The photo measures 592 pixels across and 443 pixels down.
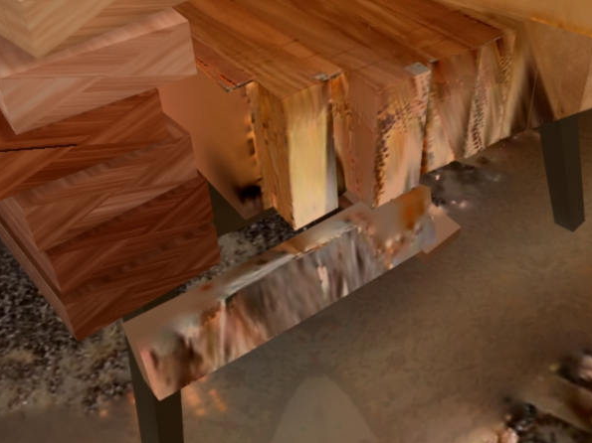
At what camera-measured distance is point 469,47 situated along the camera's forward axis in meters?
0.354

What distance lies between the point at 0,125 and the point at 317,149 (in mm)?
138

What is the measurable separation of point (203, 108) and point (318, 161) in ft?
0.205

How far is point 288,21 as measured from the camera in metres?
0.375

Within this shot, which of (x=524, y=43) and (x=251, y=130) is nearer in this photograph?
(x=251, y=130)

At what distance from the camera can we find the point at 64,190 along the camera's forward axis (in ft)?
0.922

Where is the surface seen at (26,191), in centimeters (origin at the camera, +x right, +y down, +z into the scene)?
(-10.4, -1.2, 28.2)

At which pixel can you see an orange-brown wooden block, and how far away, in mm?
(377, 142), 342 mm

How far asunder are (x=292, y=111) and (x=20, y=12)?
11.8cm

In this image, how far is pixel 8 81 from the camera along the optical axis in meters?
0.257

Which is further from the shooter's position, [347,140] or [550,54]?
[550,54]

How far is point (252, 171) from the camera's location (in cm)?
35.4

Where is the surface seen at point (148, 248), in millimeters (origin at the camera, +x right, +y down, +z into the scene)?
(-64, 12, 318)

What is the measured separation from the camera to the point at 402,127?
0.347 meters

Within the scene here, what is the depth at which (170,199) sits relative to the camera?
0.312 metres

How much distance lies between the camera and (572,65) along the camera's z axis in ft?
1.305

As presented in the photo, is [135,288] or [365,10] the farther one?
[365,10]

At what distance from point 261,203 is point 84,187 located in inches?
4.15
